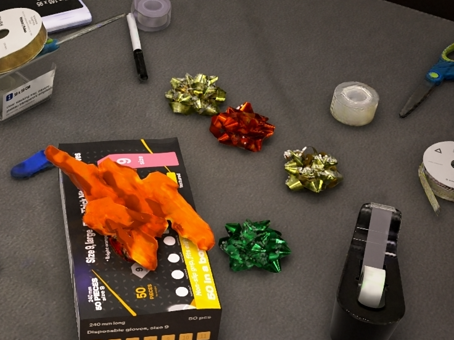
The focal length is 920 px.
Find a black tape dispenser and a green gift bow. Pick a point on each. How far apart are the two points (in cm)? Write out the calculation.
Black tape dispenser: pixel (373, 225), depth ≈ 91.8 cm
Green gift bow: pixel (245, 245), depth ≈ 94.4 cm
Offset across the image ≈ 12.7 cm
Depth offset = 94.4 − 91.8 = 2.6 cm
Straight-line distance = √(offset across the image² + depth offset²) = √(12.7² + 2.6²) = 13.0 cm
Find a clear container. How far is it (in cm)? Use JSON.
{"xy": [37, 85], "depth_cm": 108.1}
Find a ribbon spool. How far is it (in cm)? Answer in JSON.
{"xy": [19, 31], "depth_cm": 104.8}
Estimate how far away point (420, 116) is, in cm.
113.7
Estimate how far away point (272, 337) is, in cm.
89.1
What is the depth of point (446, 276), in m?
0.96
